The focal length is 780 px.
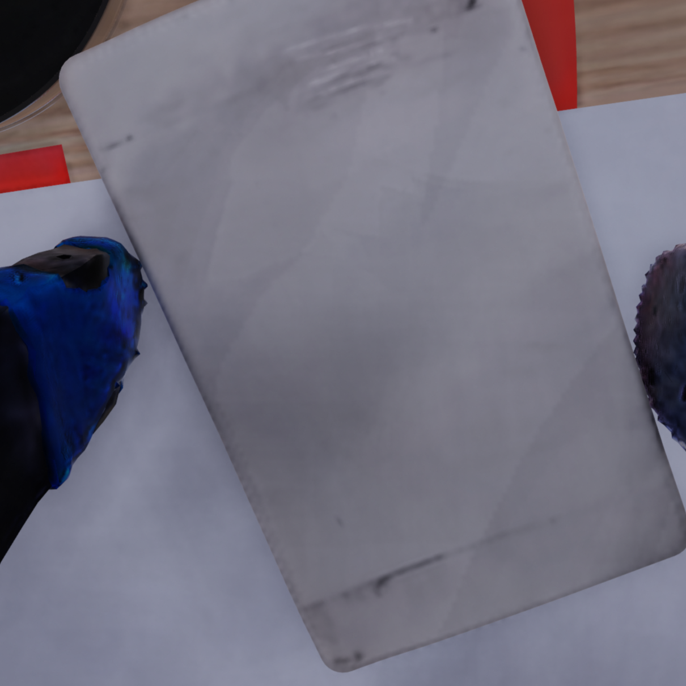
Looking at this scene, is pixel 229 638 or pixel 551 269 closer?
pixel 551 269

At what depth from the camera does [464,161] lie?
0.350ft

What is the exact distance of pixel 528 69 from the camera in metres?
0.10

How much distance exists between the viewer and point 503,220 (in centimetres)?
10.9

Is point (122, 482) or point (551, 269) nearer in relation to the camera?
point (551, 269)

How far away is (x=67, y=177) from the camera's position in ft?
0.51

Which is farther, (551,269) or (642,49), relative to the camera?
(642,49)

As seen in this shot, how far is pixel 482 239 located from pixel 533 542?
47 millimetres

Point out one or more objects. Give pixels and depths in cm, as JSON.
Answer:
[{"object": "light grey rectangular block", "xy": [263, 154], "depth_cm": 10.6}]

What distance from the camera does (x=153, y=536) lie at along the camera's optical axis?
0.572 ft

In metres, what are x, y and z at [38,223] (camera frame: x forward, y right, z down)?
(0.156, -0.061, -0.024)

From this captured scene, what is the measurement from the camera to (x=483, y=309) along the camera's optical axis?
0.11 meters

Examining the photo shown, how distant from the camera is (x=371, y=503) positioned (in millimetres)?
118

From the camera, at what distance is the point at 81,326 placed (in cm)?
9.8

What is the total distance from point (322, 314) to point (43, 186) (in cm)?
7.7

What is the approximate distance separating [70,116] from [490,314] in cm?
9.4

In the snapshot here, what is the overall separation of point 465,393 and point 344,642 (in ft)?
0.15

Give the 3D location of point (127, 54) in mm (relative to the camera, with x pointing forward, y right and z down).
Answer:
(103, -29, -38)
